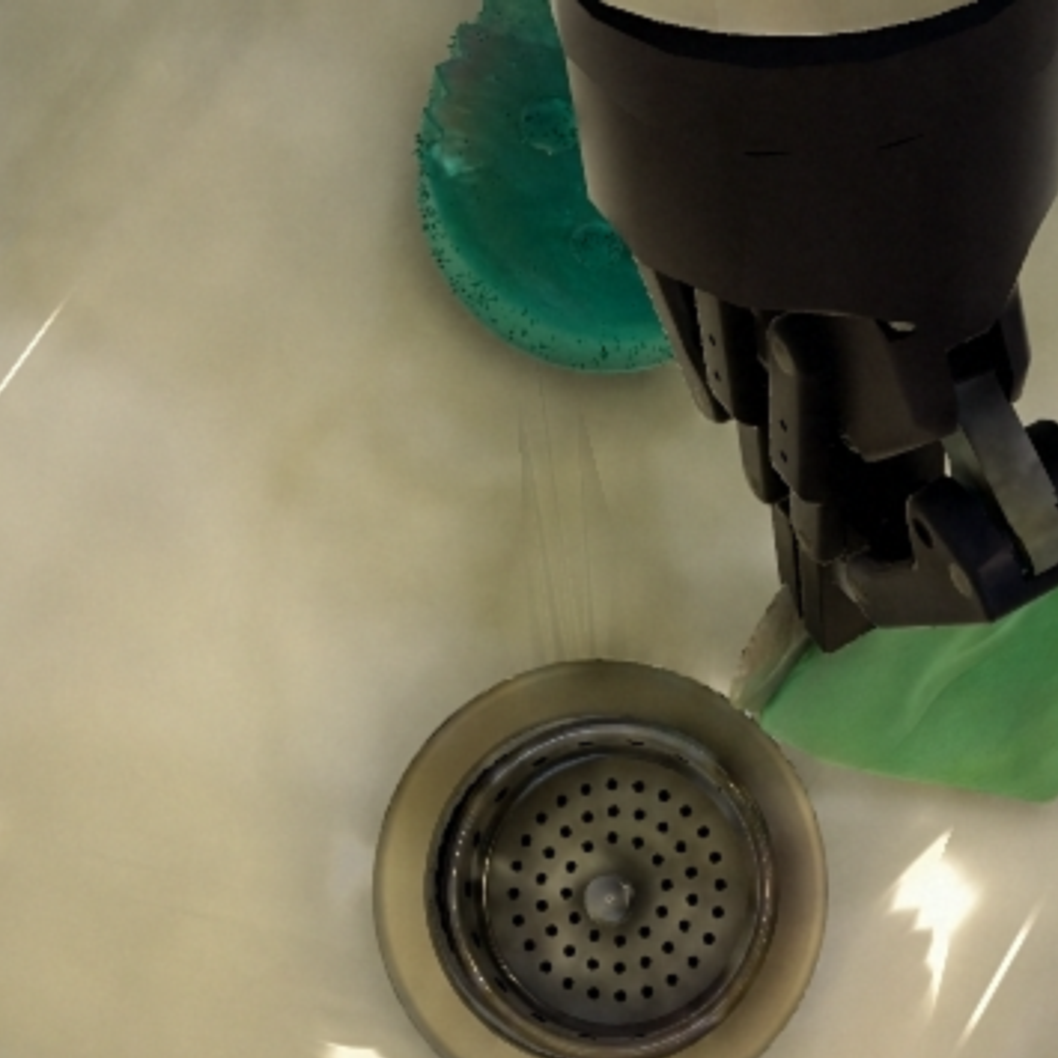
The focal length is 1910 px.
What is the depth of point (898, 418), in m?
0.291
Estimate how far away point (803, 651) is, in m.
0.400
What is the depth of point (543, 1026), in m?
0.475
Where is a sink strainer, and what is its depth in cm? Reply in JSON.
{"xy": [651, 755], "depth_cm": 50.0}
